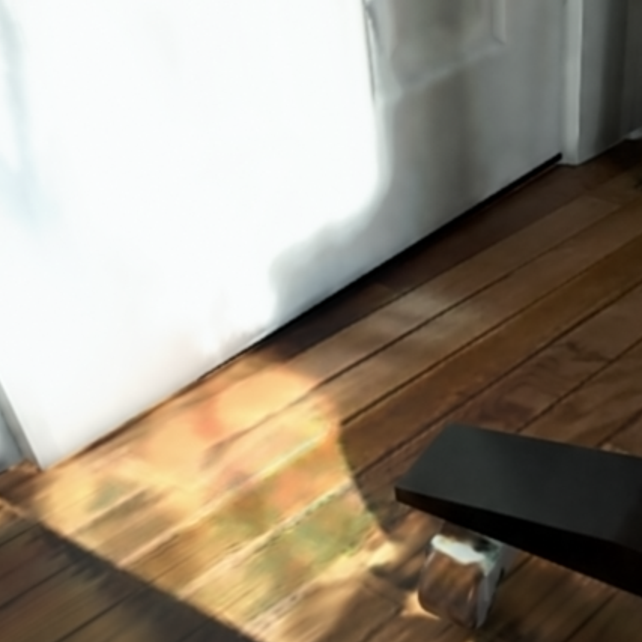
Operator: the camera and the point at (60,293) less than 320 millimetres apart? True or false?
Robot: False.
Operator: Which of these is closer to the viewer: the point at (6,145) or the point at (576,522)?
Robot: The point at (576,522).
Operator: What's nearer the camera in this picture, the point at (552,490) or the point at (208,87)?
Robot: The point at (552,490).
